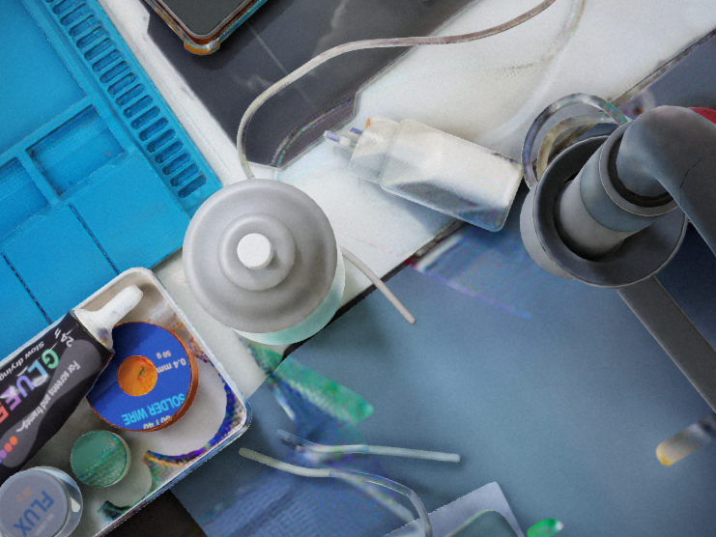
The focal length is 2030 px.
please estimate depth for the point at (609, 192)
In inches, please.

~23.9 inches

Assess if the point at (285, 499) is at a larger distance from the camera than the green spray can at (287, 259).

Yes

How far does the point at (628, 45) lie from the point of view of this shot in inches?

~40.9 inches

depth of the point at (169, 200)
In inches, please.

~40.4 inches

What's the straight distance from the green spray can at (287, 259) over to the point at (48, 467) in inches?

~8.7 inches

